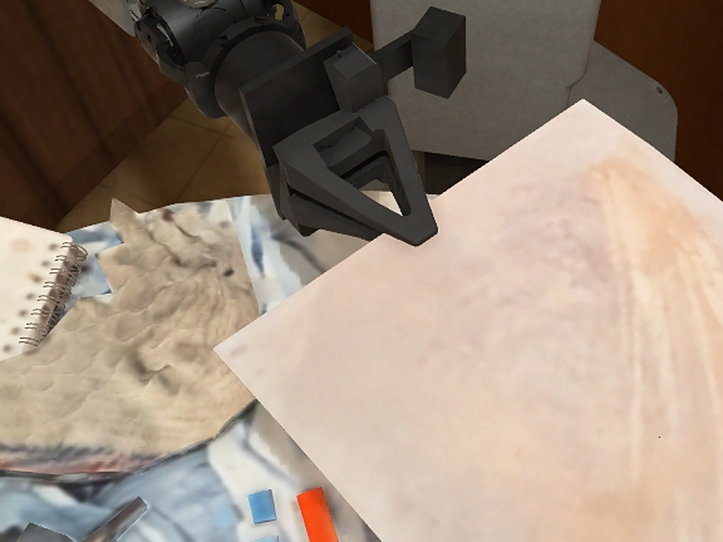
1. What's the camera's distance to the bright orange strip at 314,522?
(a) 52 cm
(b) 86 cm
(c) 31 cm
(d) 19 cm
a
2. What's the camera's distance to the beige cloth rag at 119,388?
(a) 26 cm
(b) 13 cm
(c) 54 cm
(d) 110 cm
c
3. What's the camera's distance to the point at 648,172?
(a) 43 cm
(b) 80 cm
a
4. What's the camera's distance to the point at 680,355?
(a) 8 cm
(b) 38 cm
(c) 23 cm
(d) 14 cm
b
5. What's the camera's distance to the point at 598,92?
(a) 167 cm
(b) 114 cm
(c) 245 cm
b
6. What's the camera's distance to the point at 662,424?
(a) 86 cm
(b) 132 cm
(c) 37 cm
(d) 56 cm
c
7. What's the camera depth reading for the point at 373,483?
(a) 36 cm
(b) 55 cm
a
